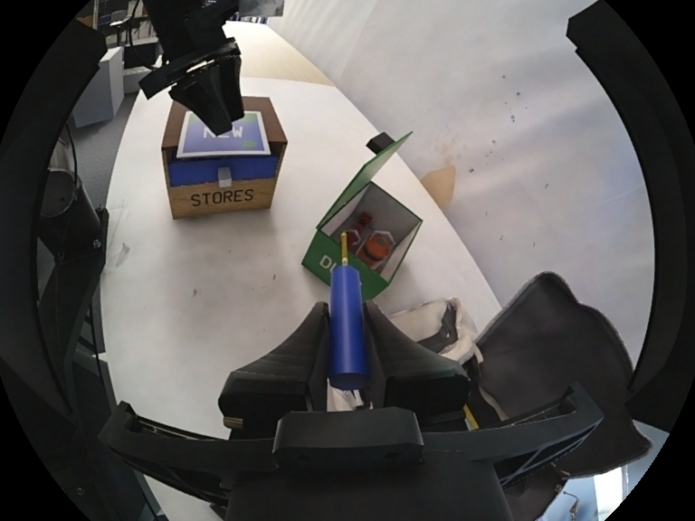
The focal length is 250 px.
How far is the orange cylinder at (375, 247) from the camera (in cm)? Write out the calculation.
Physical size ≈ 4.3 cm
Edge pixels: (365, 239), (387, 256)
Apparent size = √((387 − 365)² + (256 − 239)²) = 28 px
Distance = focal length × physical size / apparent size = 250 × 4.3 / 28 = 38.4 cm
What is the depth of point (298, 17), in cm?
107.1
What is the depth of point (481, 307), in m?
0.51
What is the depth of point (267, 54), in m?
0.89
